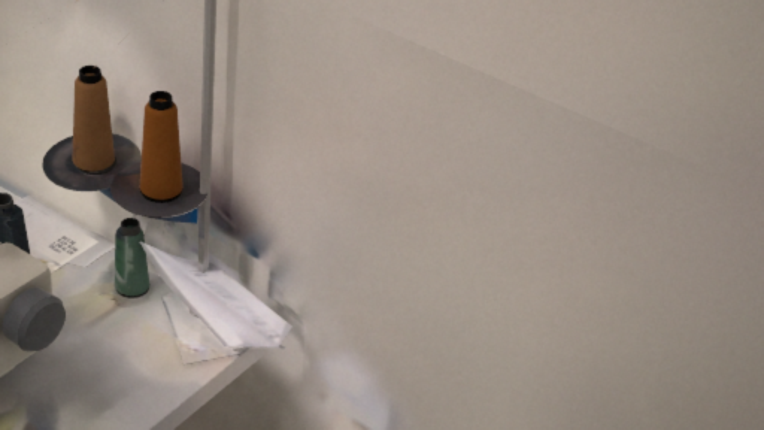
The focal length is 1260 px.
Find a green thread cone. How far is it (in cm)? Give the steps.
Position in the image: (138, 273)
Edge pixels: (132, 217), (132, 298)
Apparent size = 298 − 217 = 81 px
Real size ≈ 12.1 cm
Depth = focal length × real size ÷ apparent size = 1260 × 12.1 ÷ 81 = 188.2 cm
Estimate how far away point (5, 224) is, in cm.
166.5
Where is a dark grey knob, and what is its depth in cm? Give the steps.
Position in the image: (27, 323)
Edge pixels: (16, 346), (51, 294)
Apparent size = √((51 − 16)² + (346 − 294)²) = 63 px
Real size ≈ 7.3 cm
Depth = focal length × real size ÷ apparent size = 1260 × 7.3 ÷ 63 = 146.0 cm
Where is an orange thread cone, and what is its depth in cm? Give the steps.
Position in the image: (167, 150)
Edge pixels: (161, 91), (161, 202)
Apparent size = 202 − 91 = 111 px
Real size ≈ 15.0 cm
Depth = focal length × real size ÷ apparent size = 1260 × 15.0 ÷ 111 = 170.3 cm
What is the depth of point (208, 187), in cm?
168.0
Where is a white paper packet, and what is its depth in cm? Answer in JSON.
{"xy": [196, 341], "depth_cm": 176.6}
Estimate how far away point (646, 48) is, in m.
1.24
